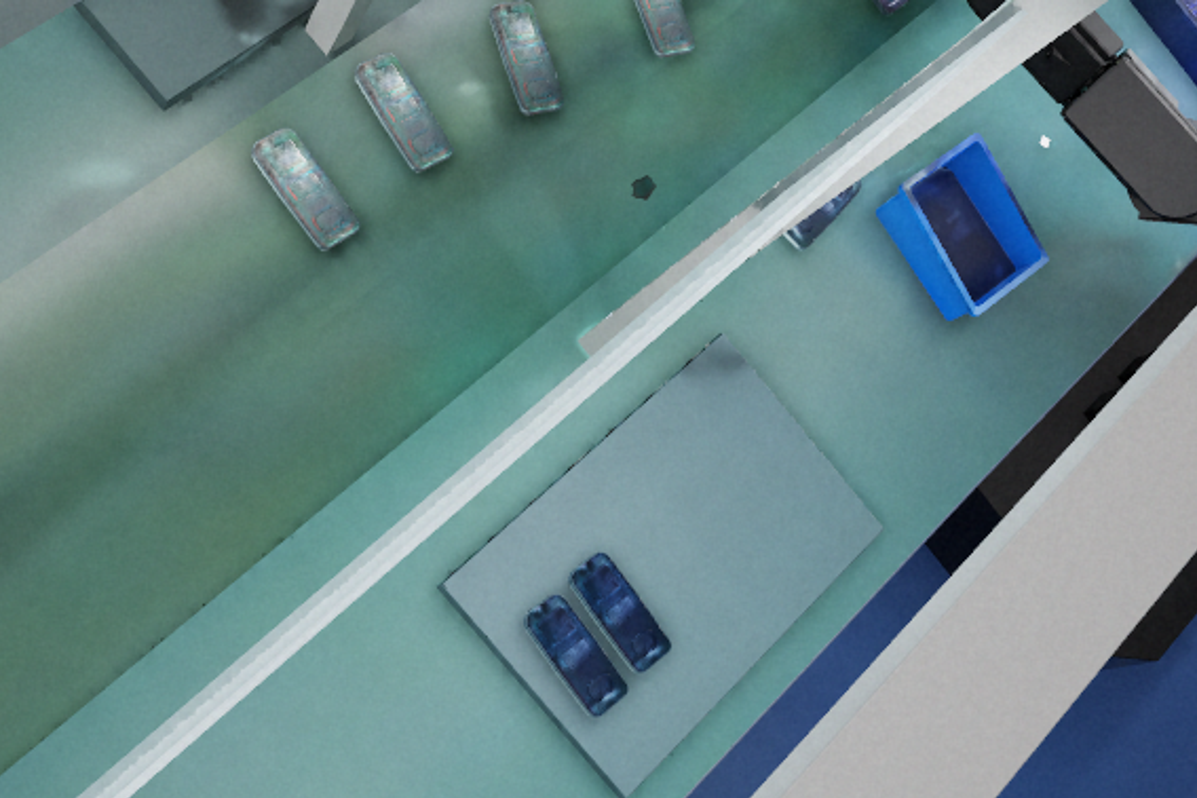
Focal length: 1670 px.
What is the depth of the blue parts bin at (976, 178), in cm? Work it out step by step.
True span: about 16.1 cm
Edge pixels: (924, 168), (1008, 293)
Span in pixels = sqrt((1008 - 924)^2 + (293 - 168)^2) = 151 px
Distance from the camera = focal length * true span / span in pixels = 1670 * 16.1 / 151 = 178.1 cm
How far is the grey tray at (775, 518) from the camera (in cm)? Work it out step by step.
True span: about 26.1 cm
Edge pixels: (576, 460), (757, 662)
Span in pixels = sqrt((757 - 576)^2 + (662 - 460)^2) = 271 px
Distance from the camera = focal length * true span / span in pixels = 1670 * 26.1 / 271 = 160.8 cm
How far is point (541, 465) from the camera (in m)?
1.571
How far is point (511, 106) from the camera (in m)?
1.651
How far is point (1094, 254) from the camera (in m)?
1.911
